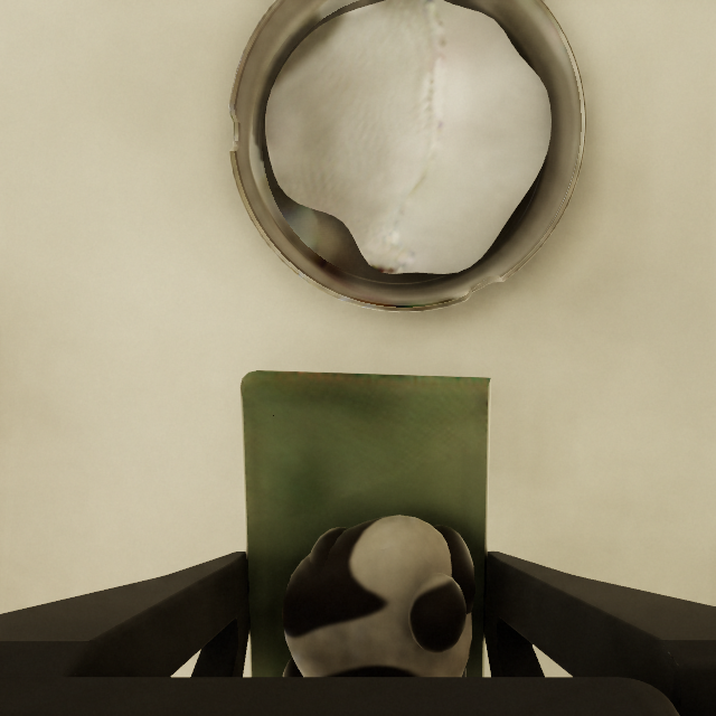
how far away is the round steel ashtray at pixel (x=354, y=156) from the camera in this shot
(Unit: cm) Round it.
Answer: 19 cm
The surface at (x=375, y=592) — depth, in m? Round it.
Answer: 0.11 m
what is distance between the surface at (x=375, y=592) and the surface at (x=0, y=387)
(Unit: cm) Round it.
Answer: 15 cm
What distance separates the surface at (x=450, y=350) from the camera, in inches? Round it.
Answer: 8 in
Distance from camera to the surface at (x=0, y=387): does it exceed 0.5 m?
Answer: no
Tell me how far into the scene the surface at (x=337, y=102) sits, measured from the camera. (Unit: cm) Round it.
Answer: 19 cm
